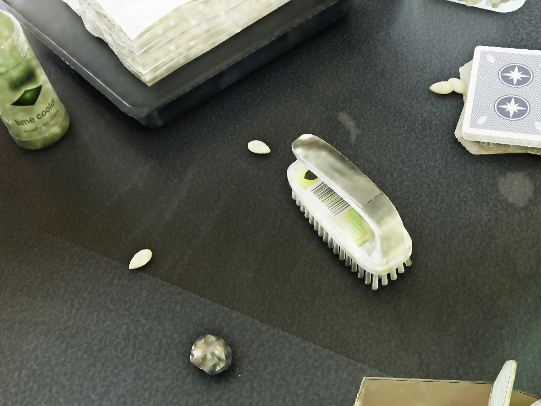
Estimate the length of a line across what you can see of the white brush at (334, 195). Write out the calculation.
Actual span ≈ 10.7 cm
Endpoints: (291, 145), (401, 272)
Apparent span = √((401 − 291)² + (272 − 145)²) = 168 px
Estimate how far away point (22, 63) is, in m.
0.499
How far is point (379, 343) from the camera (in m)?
0.428
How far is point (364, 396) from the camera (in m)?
0.310
